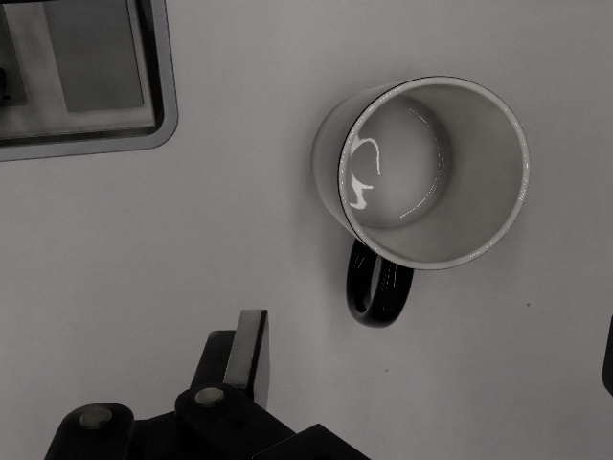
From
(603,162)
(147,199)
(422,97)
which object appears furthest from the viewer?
(603,162)

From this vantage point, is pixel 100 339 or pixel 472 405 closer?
pixel 100 339

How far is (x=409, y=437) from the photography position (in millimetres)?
386

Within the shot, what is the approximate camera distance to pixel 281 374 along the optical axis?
1.207 feet

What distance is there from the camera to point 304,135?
345 millimetres

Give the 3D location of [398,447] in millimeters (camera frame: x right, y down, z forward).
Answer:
(58, 136, 386)

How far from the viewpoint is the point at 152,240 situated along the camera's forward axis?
1.130 feet

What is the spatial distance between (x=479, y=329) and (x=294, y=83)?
18.5 cm

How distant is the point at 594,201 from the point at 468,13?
0.136m

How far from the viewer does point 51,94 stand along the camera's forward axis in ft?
1.227

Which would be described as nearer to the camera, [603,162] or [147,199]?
[147,199]

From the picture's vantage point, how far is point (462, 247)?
277mm

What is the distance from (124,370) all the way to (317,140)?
0.568 feet

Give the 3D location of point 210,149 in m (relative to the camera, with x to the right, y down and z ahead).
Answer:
(-0.053, -0.044, 0.340)

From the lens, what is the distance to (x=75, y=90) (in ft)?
1.222

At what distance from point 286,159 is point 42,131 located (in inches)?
6.33

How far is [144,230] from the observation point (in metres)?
0.343

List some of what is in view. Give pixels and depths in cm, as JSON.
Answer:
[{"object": "mug", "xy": [444, 175], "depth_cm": 34.8}]
